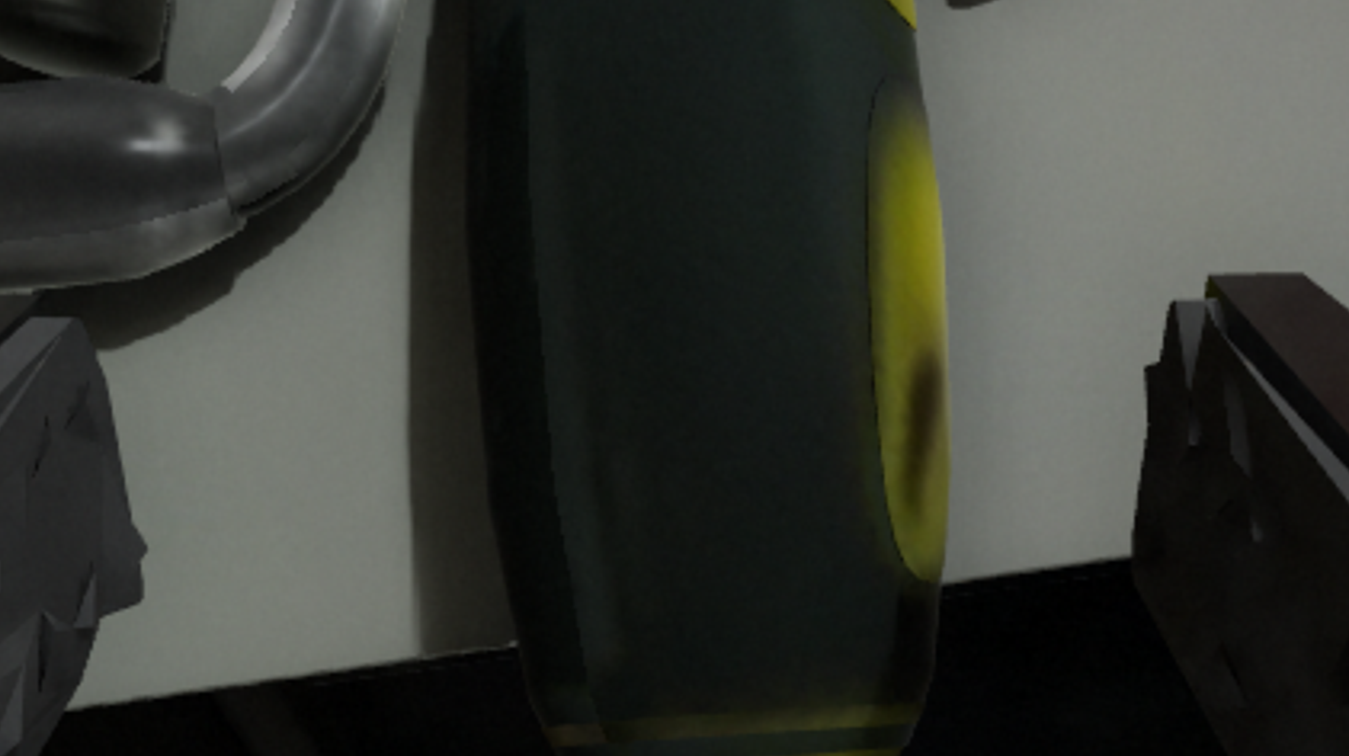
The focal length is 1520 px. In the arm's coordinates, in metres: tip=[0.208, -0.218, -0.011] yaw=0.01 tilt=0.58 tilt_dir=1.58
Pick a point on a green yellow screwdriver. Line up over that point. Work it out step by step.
Green yellow screwdriver: pixel (655, 341)
Going straight down, the gripper lands at: (648, 484)
Gap right in the image ≈ 0.000 m
Gap up in the image ≈ 0.008 m
Image right, in the arm's axes = (cos(yaw), sin(yaw)) = (cos(0.01), sin(0.01)) = (1.000, 0.010)
Image up, in the arm's axes = (-sin(yaw), cos(yaw)) = (-0.010, 1.000)
Move = gap right × image right + gap up × image up = 0.000 × (1.000, 0.010) + 0.008 × (-0.010, 1.000) = (0.000, 0.008) m
Target = tip + move = (0.208, -0.218) + (0.000, 0.008) = (0.208, -0.210) m
Length of the move = √(0.000² + 0.008²) = 0.008 m
Already lined up (within 0.02 m)? 0.008 < 0.02, so yes
